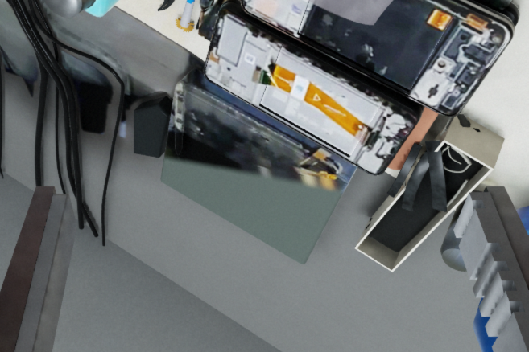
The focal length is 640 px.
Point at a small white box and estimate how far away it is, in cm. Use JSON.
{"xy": [478, 149], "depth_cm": 42.0}
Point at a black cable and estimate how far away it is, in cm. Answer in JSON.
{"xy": [35, 48], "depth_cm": 60.8}
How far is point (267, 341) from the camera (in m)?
0.78
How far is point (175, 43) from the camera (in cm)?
54.6
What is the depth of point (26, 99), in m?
0.72
